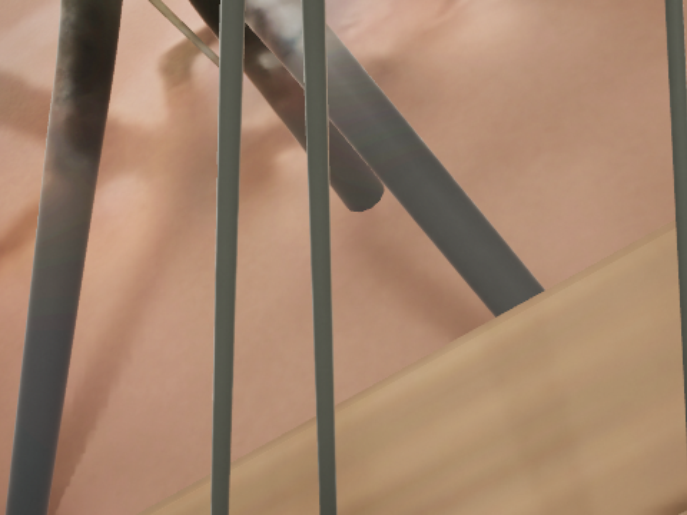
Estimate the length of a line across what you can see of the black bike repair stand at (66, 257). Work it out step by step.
Real size ≈ 3.1 cm
Opposite edges: (34, 254), (85, 259)
Size in pixels = √((85 − 34)² + (259 − 254)²) = 51 px
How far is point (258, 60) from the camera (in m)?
0.55
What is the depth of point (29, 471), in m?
0.66
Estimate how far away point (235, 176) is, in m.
0.08
